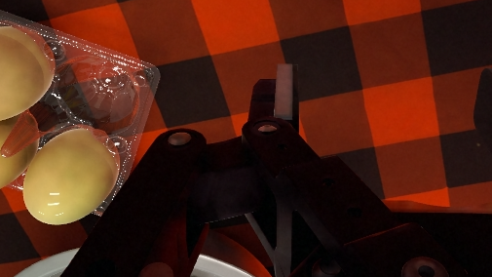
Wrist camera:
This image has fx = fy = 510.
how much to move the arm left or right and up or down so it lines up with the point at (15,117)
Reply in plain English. 0.182 m left and 0.060 m down to line up with the point at (15,117).
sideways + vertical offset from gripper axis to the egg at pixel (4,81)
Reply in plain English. In the tool frame, pointing the fingers straight at the egg at pixel (4,81) calls for a shift of 0.165 m left and 0.026 m down.
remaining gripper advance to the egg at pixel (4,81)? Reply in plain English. Approx. 0.060 m.
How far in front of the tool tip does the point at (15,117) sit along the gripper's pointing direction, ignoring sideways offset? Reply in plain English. 0.088 m from the fingertips.
